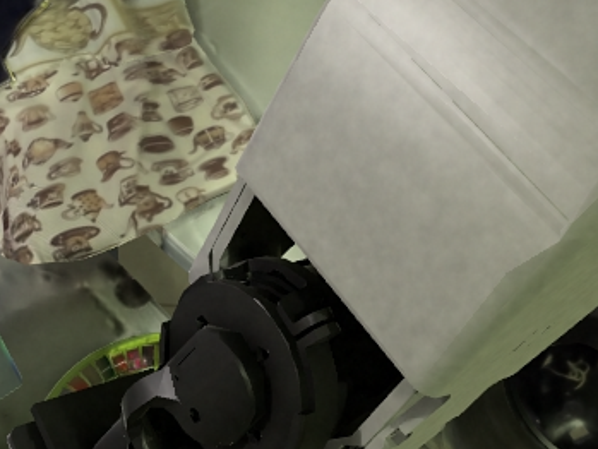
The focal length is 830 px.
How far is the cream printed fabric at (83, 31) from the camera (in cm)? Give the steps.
Physical span ≈ 15.9 cm
Edges: (1, 55), (184, 3)
Span in the image = √((184 - 1)² + (55 - 3)²) = 190 px
Depth = focal length × physical span / span in the image = 830 × 15.9 / 190 = 69.5 cm
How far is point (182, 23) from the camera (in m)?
0.69
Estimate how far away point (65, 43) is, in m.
0.66
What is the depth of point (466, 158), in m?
0.19
